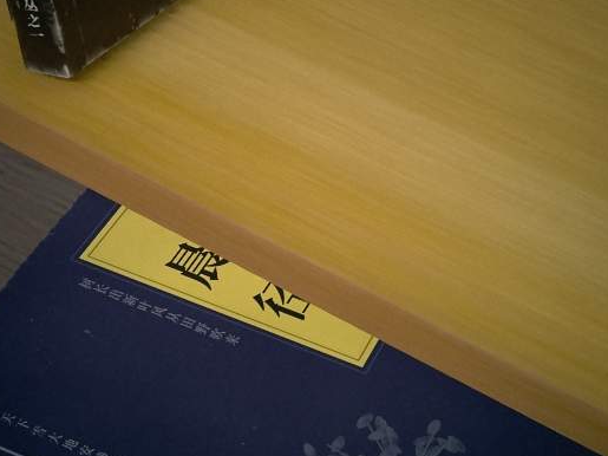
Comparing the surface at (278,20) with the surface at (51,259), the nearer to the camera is the surface at (278,20).
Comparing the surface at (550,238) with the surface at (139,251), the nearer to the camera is the surface at (550,238).
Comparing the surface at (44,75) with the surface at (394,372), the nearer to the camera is the surface at (44,75).
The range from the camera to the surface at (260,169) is 40 cm.
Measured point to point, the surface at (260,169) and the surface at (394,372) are 15 cm apart.
